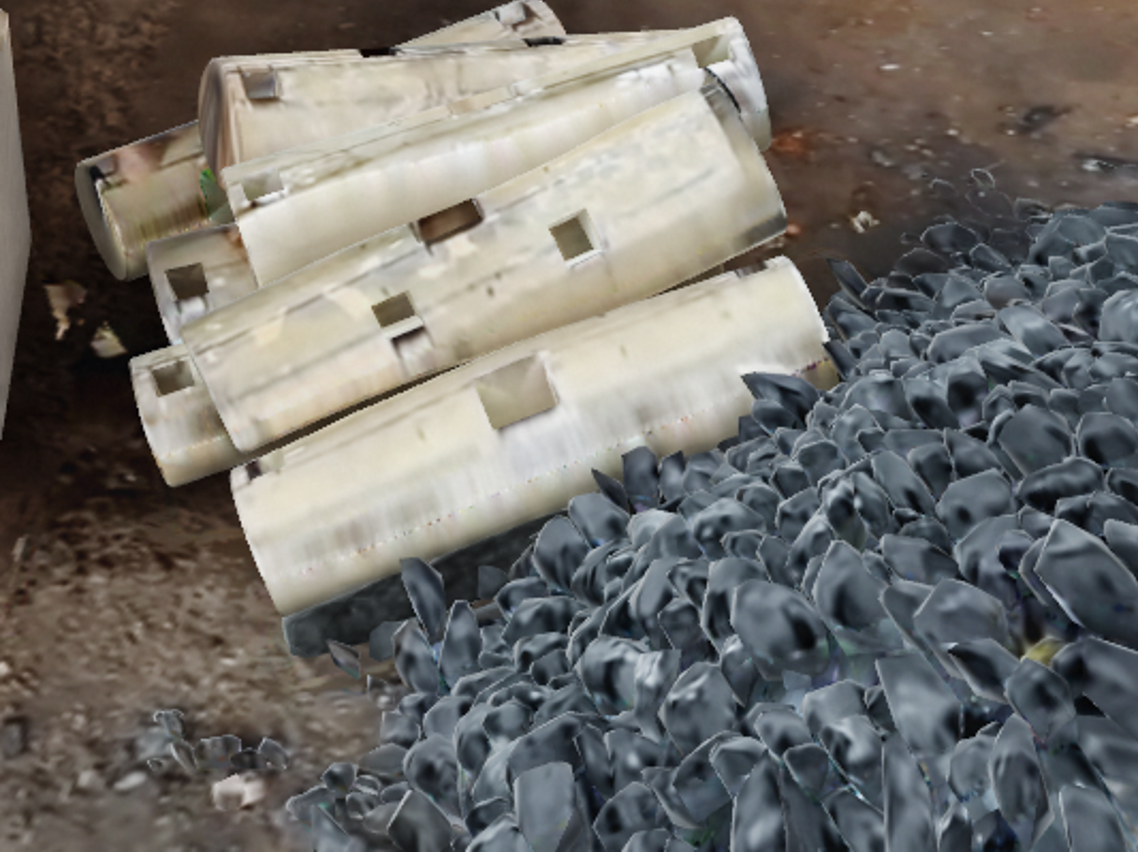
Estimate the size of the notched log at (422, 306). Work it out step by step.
Real span ≈ 25.9 cm
Endpoints: (213, 402), (759, 152)
Span in pixels = √((759 - 213)² + (402 - 152)²) = 601 px
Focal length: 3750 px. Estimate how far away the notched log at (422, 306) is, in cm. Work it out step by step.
Distance = focal length · real span / span in pixels = 3750 · 25.9 / 601 = 161.6 cm
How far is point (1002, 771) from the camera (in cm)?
132.5
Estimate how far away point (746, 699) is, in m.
1.43
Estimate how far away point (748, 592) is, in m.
1.43
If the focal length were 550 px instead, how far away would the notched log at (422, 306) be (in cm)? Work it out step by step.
Distance = focal length · real span / span in pixels = 550 · 25.9 / 601 = 23.7 cm
